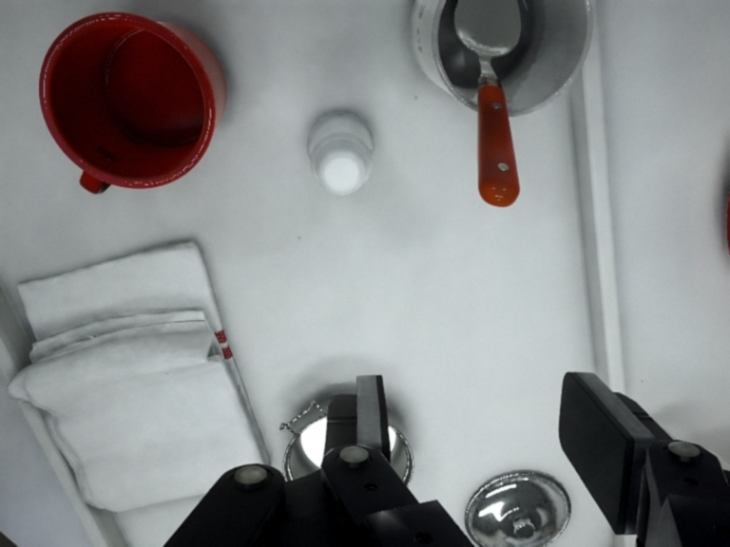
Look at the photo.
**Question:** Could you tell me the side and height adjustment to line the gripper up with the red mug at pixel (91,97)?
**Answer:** 184 mm left and 79 mm up

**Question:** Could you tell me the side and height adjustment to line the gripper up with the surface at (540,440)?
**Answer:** 130 mm right and 195 mm down

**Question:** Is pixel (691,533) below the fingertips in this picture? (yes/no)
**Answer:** yes

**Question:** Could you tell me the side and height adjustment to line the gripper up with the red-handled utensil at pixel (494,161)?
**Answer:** 34 mm right and 51 mm up

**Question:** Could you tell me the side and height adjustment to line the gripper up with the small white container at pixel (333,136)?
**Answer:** 38 mm left and 57 mm up

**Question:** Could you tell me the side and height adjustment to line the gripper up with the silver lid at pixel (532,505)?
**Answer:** 126 mm right and 255 mm down

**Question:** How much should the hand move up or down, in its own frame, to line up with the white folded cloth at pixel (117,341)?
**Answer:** 90 mm down

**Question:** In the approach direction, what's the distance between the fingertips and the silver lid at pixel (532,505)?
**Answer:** 320 mm

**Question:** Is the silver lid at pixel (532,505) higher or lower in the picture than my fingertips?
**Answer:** lower

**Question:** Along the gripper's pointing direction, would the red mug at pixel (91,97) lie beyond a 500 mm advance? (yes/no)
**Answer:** no

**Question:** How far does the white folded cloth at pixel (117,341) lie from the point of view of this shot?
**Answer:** 464 mm

